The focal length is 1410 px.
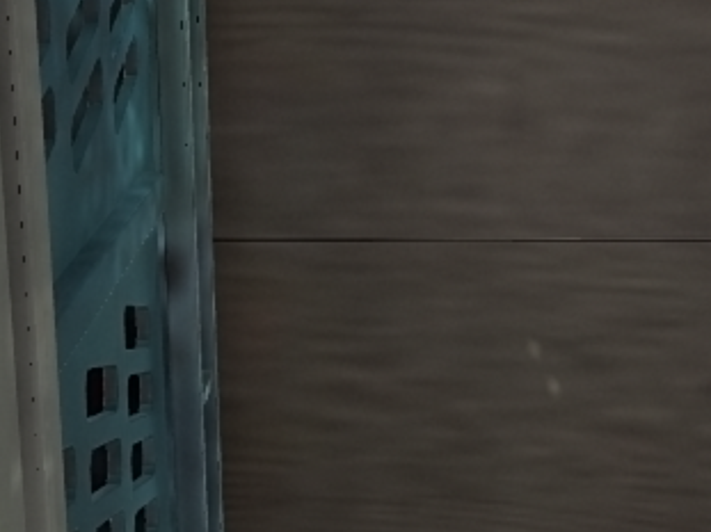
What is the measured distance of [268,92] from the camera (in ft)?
0.690

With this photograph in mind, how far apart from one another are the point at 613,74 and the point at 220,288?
0.067 metres

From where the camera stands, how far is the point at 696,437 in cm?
22.3

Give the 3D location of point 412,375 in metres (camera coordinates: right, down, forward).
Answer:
(0.009, 0.017, 0.221)

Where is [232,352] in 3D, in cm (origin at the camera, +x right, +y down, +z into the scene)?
(-1.9, 1.4, 22.0)

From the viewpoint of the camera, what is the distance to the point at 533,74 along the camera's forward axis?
21.0 centimetres

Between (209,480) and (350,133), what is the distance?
5.9 centimetres

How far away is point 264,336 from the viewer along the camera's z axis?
0.220m

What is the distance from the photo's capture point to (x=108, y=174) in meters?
0.167

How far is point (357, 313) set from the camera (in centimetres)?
21.9

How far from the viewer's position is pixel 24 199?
0.290 ft

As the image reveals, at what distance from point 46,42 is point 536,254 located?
0.328 ft

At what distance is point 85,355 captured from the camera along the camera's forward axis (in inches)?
6.05

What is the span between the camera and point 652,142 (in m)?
0.212

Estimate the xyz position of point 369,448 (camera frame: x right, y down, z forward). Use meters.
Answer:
(0.002, 0.029, 0.224)

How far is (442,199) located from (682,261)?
0.037 m

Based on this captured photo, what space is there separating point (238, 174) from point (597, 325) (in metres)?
0.059
